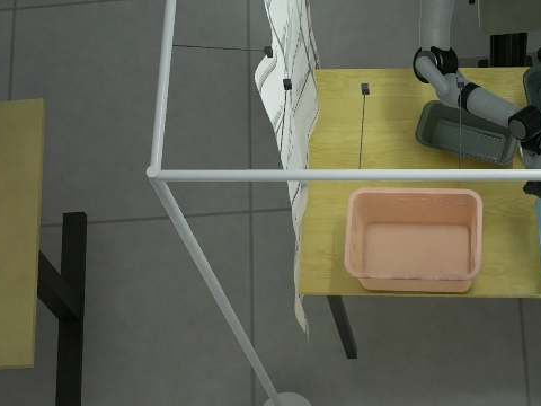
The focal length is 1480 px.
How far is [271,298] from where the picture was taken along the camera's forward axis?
176.54 inches

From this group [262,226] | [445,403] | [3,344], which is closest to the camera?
[3,344]

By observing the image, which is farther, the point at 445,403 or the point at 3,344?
the point at 445,403

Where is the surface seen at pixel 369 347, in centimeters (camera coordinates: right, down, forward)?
(29.2, 42.9, 438.2)

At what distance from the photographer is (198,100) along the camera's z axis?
4.772 metres

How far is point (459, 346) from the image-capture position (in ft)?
14.256

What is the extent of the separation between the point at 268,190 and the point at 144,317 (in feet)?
1.815

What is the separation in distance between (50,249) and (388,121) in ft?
4.404

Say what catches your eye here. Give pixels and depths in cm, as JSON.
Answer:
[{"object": "pink storage bin", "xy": [399, 241], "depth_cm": 368.4}]

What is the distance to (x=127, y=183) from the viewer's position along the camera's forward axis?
4697mm

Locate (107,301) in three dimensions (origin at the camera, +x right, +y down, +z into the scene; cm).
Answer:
(-50.2, 30.4, 455.5)

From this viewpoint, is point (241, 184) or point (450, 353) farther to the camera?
point (241, 184)

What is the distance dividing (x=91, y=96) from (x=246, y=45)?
0.531 meters

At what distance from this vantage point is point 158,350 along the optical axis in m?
4.472

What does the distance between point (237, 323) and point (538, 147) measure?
2.625ft

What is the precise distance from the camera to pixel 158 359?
14.637 ft

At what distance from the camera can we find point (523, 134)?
3197 millimetres

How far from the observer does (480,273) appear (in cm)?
363.5
